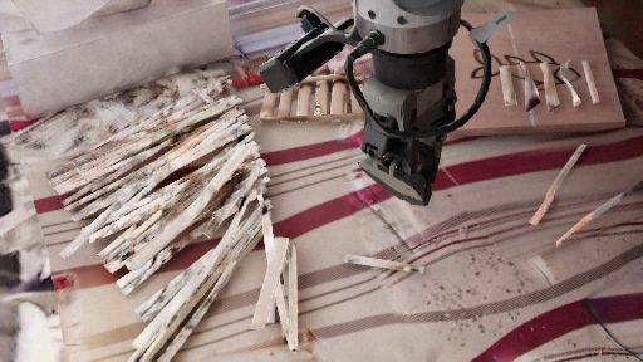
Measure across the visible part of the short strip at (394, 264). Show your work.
Real size ≈ 6.8 cm
Edges: (344, 257), (424, 269)
Size in pixels = √((424 - 344)² + (269 - 257)²) = 81 px
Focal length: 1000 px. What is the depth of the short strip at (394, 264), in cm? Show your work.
Depth = focal length × real size / size in pixels = 1000 × 6.8 / 81 = 84.0 cm
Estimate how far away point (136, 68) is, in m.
1.028
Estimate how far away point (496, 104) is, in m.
0.963
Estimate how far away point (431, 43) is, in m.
0.701
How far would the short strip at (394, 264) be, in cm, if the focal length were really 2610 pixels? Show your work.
Depth = focal length × real size / size in pixels = 2610 × 6.8 / 81 = 219.1 cm
